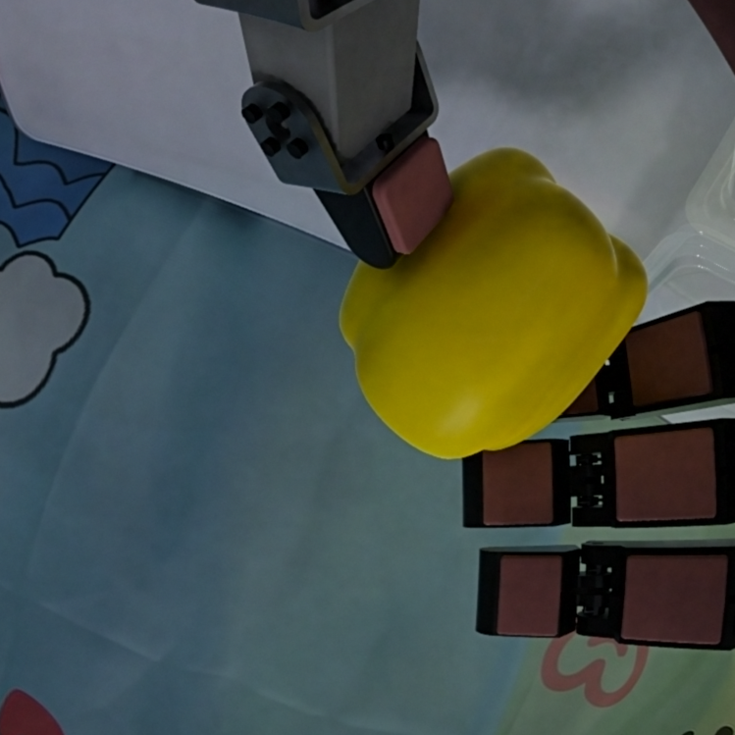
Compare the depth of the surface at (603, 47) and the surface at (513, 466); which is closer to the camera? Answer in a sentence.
The surface at (513, 466) is closest.
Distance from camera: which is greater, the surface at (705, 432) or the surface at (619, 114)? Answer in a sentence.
The more distant is the surface at (619, 114).
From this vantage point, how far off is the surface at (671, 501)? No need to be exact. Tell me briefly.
11 centimetres, roughly.
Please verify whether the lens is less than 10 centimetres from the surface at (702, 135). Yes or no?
no
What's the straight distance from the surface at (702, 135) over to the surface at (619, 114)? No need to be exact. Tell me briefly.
Estimated: 5 centimetres.
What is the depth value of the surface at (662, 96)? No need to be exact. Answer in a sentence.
The camera is 19 centimetres from the surface at (662, 96).
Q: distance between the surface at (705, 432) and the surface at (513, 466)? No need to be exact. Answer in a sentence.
It comes to 6 centimetres.
